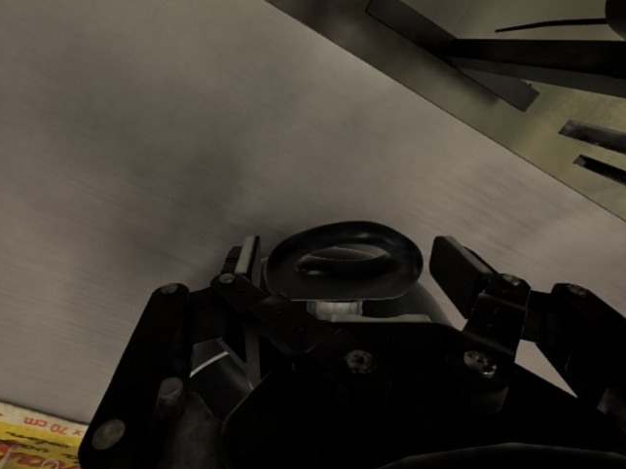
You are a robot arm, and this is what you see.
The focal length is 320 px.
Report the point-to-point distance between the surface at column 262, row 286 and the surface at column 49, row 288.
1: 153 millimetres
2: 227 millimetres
2
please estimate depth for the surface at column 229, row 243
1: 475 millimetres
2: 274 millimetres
2
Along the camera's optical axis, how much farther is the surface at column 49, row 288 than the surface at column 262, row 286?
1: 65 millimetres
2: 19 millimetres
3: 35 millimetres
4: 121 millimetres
1
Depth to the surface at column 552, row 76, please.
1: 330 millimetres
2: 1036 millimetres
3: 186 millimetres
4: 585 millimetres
4
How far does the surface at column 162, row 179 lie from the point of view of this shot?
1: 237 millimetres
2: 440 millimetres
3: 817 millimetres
1
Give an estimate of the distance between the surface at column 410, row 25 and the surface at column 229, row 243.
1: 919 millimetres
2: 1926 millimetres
1
